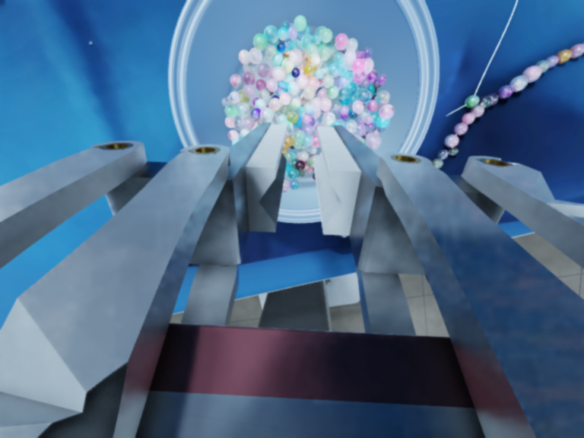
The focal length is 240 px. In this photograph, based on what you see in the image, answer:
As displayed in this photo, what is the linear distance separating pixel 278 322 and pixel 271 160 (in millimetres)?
523

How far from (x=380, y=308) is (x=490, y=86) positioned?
8.51 inches

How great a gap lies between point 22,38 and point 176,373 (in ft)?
1.007

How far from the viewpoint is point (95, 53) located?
0.614 feet

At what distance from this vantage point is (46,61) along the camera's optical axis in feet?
0.626

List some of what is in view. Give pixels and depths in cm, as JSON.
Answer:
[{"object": "bead string", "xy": [468, 118], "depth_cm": 17.5}]

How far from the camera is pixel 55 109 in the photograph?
0.200 metres

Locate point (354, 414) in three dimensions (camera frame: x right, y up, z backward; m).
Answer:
(0.004, -0.012, -0.015)

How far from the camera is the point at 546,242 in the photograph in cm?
93.7

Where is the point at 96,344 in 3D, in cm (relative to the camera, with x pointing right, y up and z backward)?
(-1.1, -0.7, -1.4)

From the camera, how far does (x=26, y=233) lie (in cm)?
2.7

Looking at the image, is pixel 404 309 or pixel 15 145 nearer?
pixel 404 309

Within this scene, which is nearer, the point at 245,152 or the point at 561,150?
the point at 245,152

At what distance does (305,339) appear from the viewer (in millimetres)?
20

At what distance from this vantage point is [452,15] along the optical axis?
167 mm

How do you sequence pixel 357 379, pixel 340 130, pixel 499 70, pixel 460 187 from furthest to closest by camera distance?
1. pixel 499 70
2. pixel 340 130
3. pixel 460 187
4. pixel 357 379

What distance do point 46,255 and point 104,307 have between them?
1.039 feet

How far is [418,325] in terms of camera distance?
1.064m
